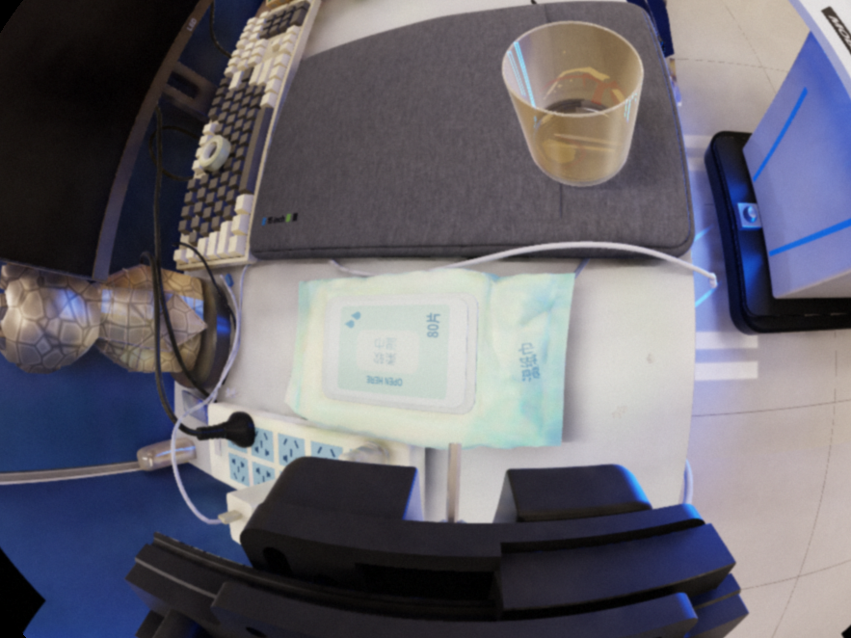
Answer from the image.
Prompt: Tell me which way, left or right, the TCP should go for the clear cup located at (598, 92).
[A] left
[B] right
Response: B

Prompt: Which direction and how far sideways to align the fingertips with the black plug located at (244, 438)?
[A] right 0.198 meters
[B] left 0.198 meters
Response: B

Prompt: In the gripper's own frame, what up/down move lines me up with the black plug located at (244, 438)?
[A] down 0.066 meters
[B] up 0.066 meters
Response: A

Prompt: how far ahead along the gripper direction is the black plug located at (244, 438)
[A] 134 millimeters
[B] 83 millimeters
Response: A

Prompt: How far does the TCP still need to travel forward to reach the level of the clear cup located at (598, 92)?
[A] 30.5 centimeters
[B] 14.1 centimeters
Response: B

